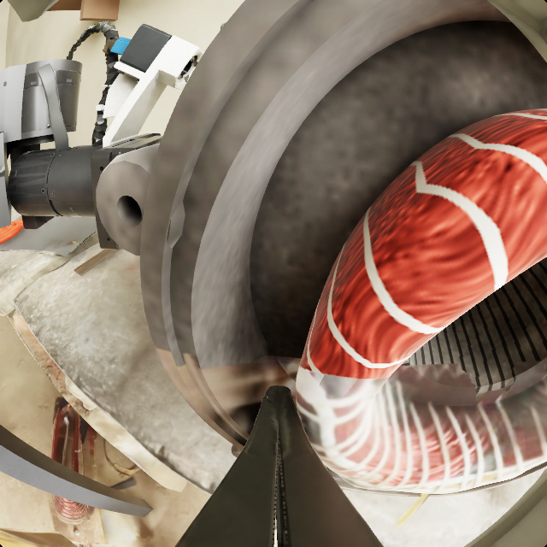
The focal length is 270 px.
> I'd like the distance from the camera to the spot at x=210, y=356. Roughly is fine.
About 7 centimeters.
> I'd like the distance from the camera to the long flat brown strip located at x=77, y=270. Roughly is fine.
About 29 centimeters.
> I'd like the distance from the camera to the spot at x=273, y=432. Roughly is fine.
About 6 centimeters.
